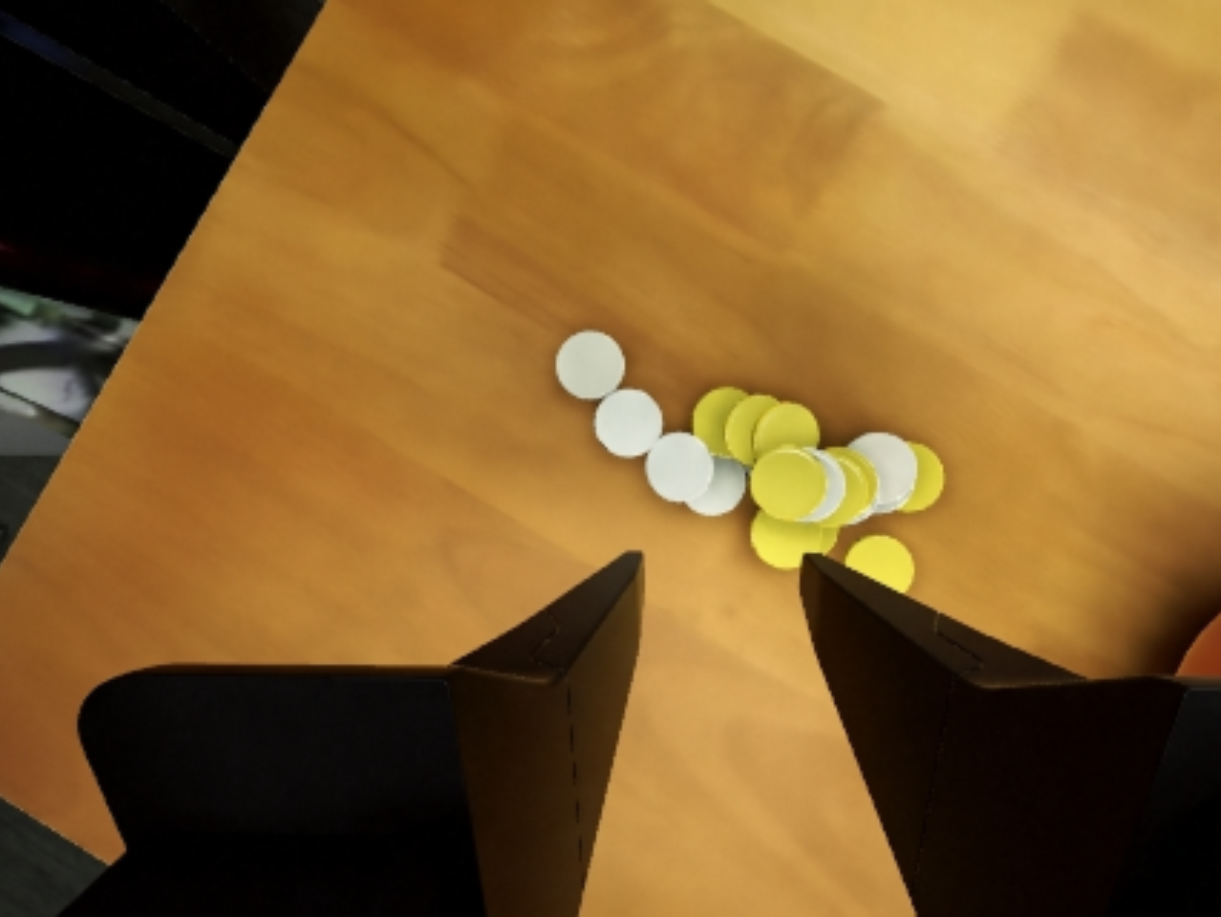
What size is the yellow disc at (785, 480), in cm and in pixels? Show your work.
Actual size ≈ 2.8 cm
Edges: (754, 465), (822, 499)
Apparent size = √((822 - 754)² + (499 - 465)²) = 76 px
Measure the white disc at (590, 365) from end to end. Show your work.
Actual size ≈ 2.8 cm
Edges: (590, 332), (590, 400)
Apparent size = 400 - 332 = 68 px
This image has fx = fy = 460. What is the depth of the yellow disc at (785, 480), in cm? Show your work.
Distance from the camera = focal length · actual size / apparent size = 460 · 2.8 / 76 = 16.9 cm
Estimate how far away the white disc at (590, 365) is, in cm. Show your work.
Distance from the camera = focal length · actual size / apparent size = 460 · 2.8 / 68 = 18.9 cm
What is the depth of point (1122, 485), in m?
0.189
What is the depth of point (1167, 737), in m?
0.032
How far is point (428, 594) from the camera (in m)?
0.196
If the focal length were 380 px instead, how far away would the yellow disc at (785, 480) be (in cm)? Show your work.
Distance from the camera = focal length · actual size / apparent size = 380 · 2.8 / 76 = 14.0 cm
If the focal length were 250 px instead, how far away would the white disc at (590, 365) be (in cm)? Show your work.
Distance from the camera = focal length · actual size / apparent size = 250 · 2.8 / 68 = 10.3 cm
